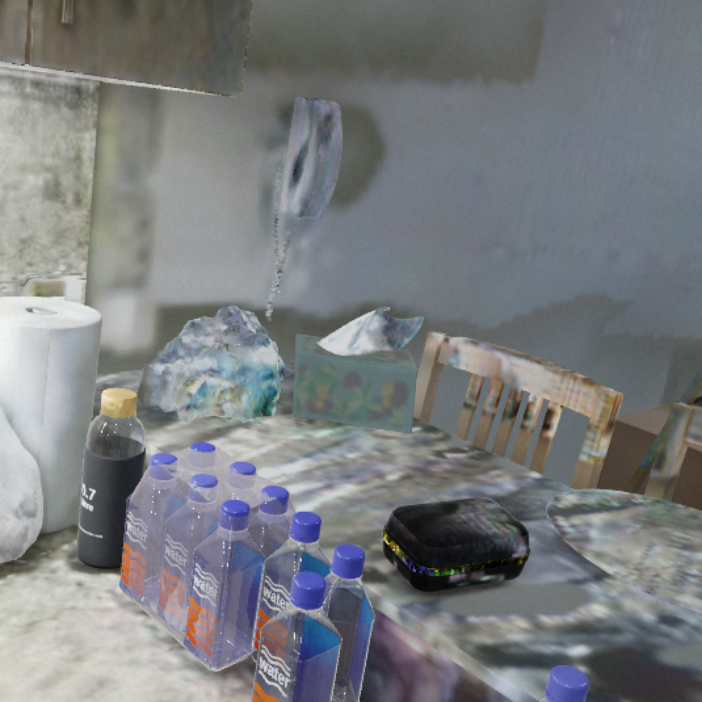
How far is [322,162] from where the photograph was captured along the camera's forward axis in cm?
154.2

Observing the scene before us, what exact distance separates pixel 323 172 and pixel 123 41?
63.4 centimetres

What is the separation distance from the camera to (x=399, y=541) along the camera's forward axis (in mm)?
937

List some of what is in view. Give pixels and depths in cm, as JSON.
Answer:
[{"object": "water bottle", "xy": [299, 692], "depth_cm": 78.7}, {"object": "hanging bluish-grey fixture", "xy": [311, 194], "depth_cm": 156.4}, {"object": "black pouch", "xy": [476, 537], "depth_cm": 93.0}]

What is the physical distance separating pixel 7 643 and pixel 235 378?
0.468 metres

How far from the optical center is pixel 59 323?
1111 mm

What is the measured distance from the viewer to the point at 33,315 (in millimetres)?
1127

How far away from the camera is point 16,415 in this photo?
1.108 m

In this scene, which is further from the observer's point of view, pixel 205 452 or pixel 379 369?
pixel 379 369

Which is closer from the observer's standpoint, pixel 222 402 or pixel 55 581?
pixel 55 581

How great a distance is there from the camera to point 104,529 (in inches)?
42.54

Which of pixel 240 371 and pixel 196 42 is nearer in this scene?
pixel 196 42

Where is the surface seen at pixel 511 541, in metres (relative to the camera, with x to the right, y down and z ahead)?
(0.170, 0.203, 0.947)

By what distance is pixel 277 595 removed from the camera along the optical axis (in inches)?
36.15

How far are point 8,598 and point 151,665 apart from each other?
20.4 cm

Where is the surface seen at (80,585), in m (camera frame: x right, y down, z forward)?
(-0.325, 0.283, 1.055)

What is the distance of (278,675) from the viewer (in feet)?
2.606

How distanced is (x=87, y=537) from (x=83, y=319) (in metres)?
0.279
